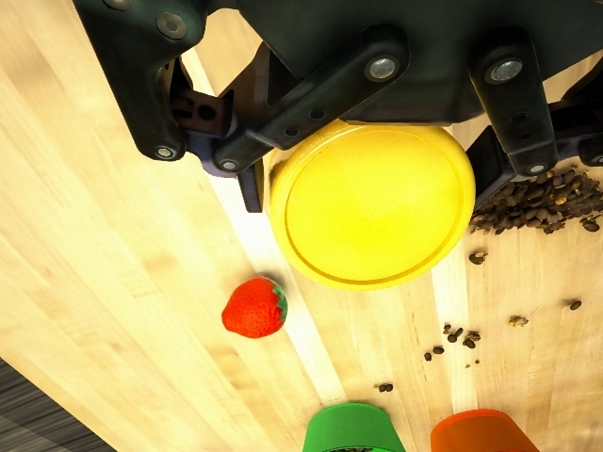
In this image, is the red toy narrower than 90 millimetres? Write 1 for yes and 0 for no.

1

